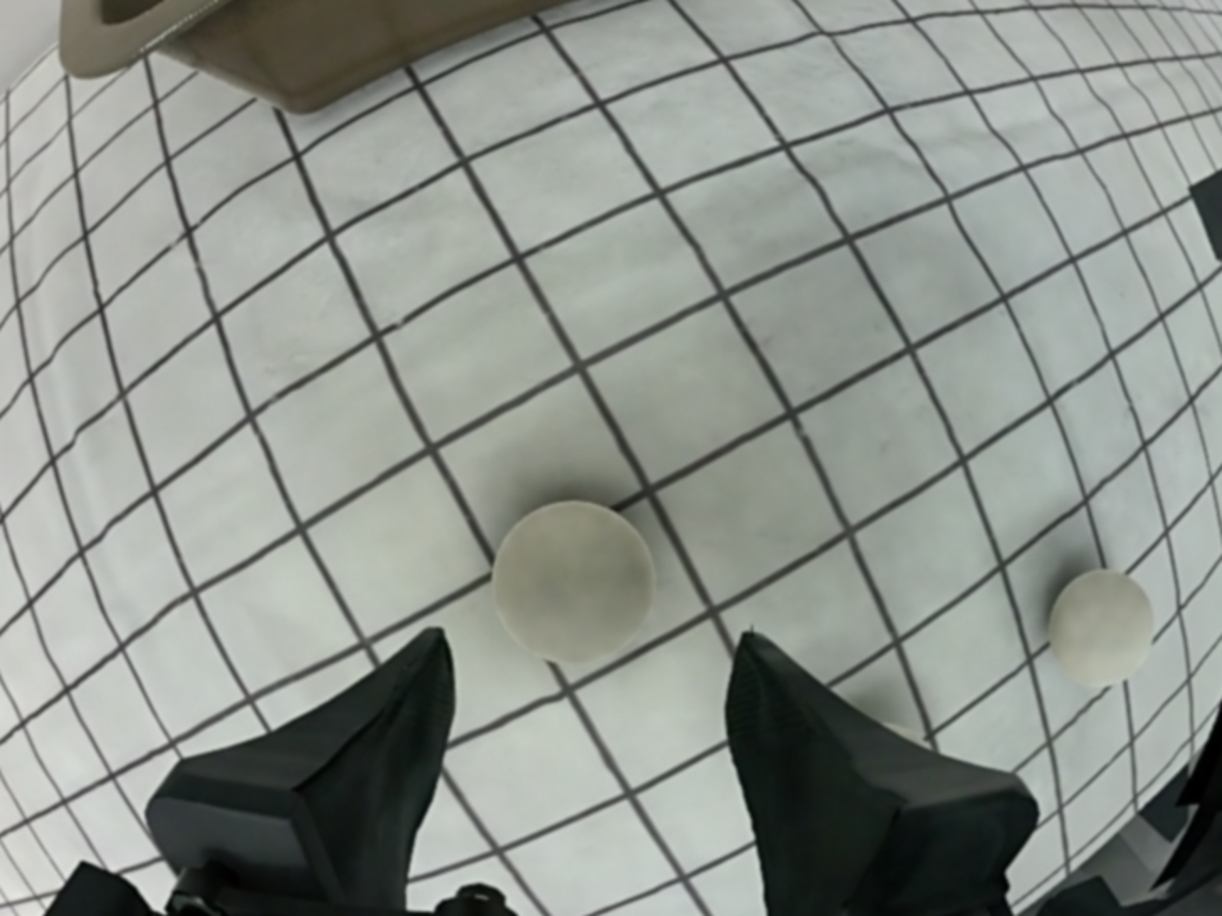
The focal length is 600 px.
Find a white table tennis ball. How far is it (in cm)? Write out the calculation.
Position in the image: (568, 600)
Edges: (492, 582), (655, 582)
Apparent span = 655 - 492 = 163 px
Actual span: about 3.8 cm
Distance = focal length * actual span / apparent span = 600 * 3.8 / 163 = 14.0 cm
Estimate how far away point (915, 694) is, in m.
0.171
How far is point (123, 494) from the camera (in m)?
0.164
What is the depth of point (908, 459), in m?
0.167
